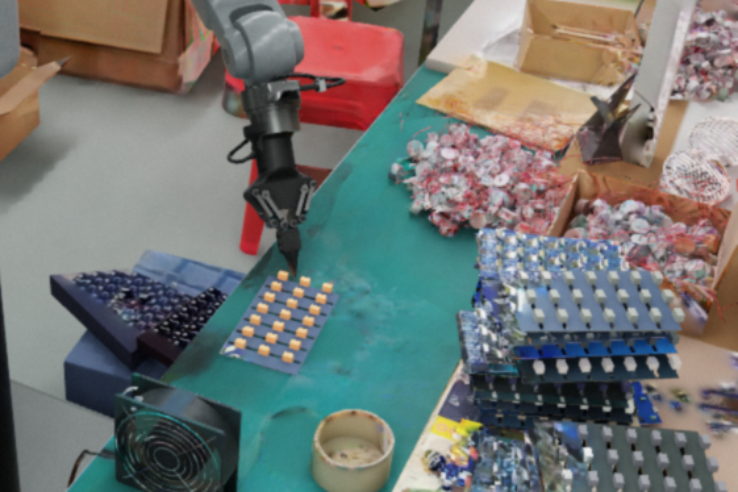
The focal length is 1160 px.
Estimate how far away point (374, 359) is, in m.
1.376
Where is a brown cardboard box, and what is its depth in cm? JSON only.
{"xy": [568, 36], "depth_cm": 210.3}
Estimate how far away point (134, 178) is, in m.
3.020
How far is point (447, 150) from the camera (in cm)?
169.1
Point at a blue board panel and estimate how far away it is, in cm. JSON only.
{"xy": [274, 349], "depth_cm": 137.4}
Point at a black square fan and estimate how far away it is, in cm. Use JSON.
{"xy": [175, 453], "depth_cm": 113.7}
